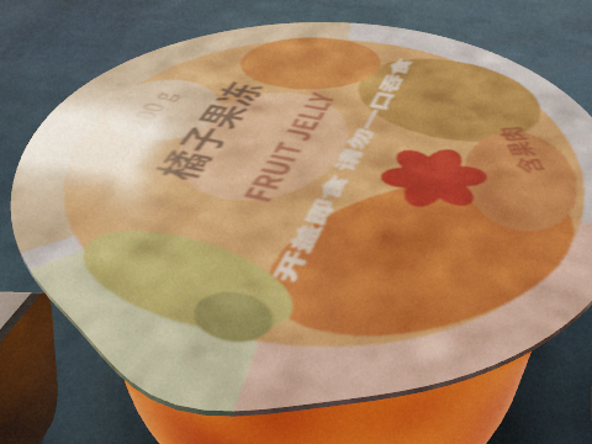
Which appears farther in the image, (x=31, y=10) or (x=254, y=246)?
(x=31, y=10)

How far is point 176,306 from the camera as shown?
0.379 feet

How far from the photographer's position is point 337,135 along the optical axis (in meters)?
0.14

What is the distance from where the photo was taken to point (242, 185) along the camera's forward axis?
0.441 ft

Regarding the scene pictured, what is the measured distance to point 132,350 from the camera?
0.11 meters

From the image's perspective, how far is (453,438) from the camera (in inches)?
5.24

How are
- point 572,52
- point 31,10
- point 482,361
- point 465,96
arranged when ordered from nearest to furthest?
point 482,361, point 465,96, point 572,52, point 31,10

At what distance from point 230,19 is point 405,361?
0.21 m

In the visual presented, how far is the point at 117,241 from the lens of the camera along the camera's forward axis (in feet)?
0.41

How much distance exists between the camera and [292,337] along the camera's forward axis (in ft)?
0.36

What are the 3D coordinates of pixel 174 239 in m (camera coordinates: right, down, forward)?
(-0.016, 0.002, 0.125)

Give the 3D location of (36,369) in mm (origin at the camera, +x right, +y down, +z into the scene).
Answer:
(-39, 22, 140)

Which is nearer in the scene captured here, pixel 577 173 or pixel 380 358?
pixel 380 358

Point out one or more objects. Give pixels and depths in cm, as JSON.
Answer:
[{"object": "orange cup", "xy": [449, 185], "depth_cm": 13.4}]

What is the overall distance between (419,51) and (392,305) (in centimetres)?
6.5

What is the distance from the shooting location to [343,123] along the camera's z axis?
147 mm

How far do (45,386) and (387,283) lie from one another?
0.06 meters
